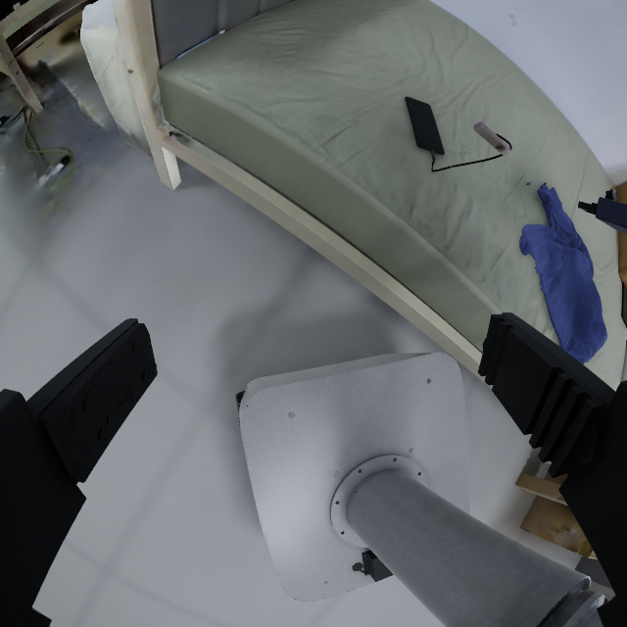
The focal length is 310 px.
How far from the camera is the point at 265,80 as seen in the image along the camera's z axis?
487 millimetres

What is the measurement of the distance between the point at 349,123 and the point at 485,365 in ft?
1.927

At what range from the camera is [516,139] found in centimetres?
67.6

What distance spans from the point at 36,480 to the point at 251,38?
2.638 feet

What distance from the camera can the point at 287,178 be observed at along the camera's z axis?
0.589m

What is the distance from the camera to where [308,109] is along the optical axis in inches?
19.67

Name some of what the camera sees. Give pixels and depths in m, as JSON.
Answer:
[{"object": "smartphone", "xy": [429, 141], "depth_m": 0.553}, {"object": "blue shirt", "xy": [579, 337], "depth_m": 0.601}]

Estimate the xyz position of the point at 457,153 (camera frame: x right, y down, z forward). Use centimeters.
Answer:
(32.3, -36.1, 58.3)

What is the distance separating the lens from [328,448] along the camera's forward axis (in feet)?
1.991

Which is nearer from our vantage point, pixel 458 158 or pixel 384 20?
pixel 458 158

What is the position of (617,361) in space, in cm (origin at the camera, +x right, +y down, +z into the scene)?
(108.6, 17.0, 71.8)

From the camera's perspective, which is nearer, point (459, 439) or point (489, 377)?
point (489, 377)

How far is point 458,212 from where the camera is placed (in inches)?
21.78

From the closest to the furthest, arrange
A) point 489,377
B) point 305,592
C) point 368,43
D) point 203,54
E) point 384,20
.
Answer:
point 489,377
point 203,54
point 305,592
point 368,43
point 384,20

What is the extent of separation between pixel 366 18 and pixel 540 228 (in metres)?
0.777

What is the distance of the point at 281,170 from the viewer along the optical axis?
574 millimetres

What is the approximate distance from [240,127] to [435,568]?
0.798m

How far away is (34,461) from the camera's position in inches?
1.16
